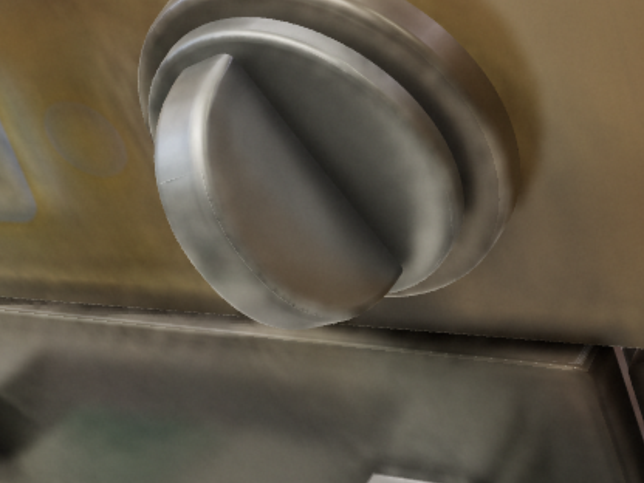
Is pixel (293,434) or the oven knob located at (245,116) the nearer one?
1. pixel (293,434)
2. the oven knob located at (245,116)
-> 2
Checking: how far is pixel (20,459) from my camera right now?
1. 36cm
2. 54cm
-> 1
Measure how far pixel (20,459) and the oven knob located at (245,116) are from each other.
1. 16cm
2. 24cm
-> 1
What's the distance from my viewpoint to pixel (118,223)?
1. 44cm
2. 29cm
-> 2
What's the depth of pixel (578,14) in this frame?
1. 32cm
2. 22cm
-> 2
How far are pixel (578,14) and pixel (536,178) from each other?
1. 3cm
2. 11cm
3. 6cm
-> 1
